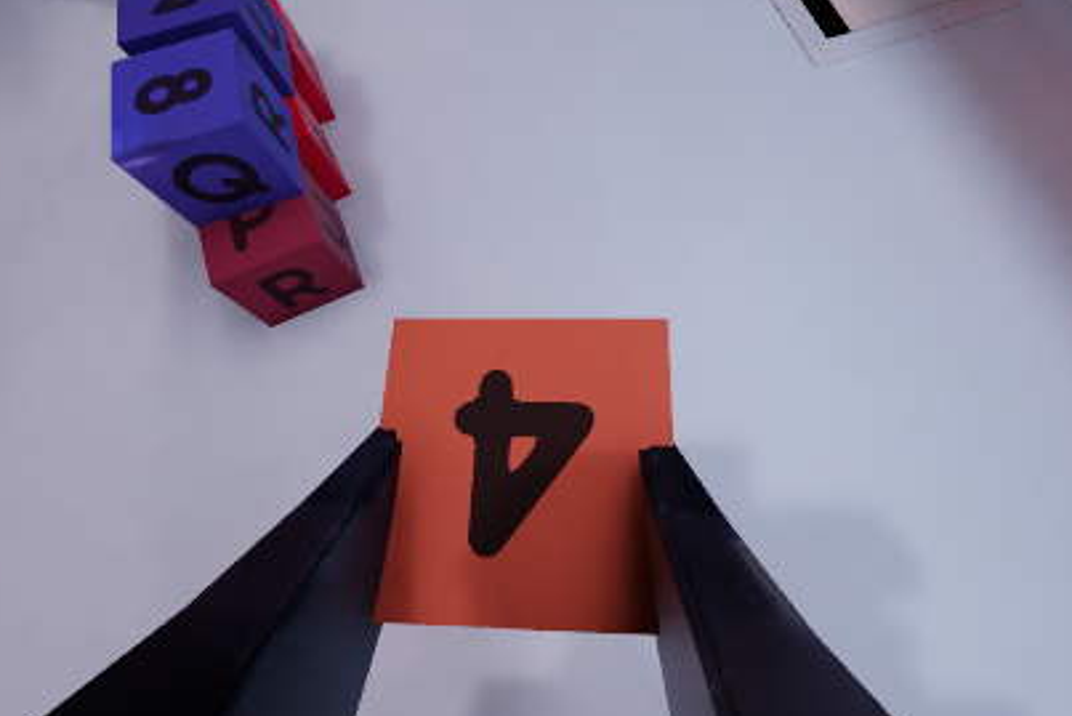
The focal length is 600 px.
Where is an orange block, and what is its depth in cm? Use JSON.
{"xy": [522, 536], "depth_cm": 9.3}
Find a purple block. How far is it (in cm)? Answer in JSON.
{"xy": [176, 99], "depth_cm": 22.5}
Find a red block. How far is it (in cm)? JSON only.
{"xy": [307, 243], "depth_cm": 25.4}
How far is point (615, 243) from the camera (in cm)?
29.6
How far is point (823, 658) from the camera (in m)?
0.062
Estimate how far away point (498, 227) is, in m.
0.306
